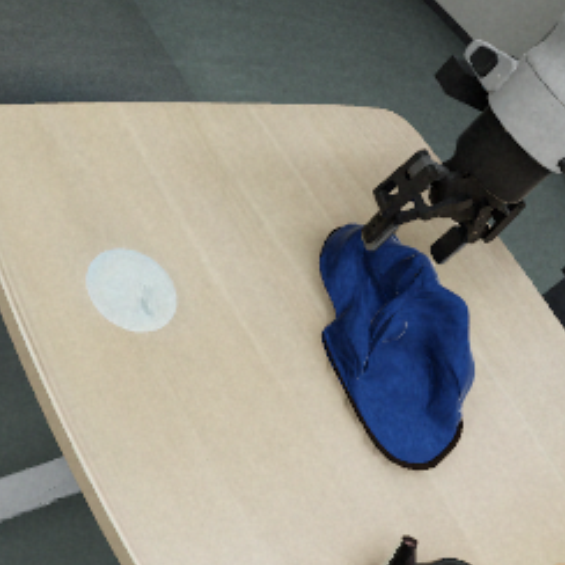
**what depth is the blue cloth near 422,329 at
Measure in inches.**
20.4 inches

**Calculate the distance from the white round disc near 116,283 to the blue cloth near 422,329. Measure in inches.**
10.3 inches

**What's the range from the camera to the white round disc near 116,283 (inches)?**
17.1 inches

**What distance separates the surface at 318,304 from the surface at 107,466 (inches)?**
10.2 inches

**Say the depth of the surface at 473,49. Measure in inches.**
18.0 inches

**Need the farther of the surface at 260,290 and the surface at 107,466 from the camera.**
The surface at 260,290

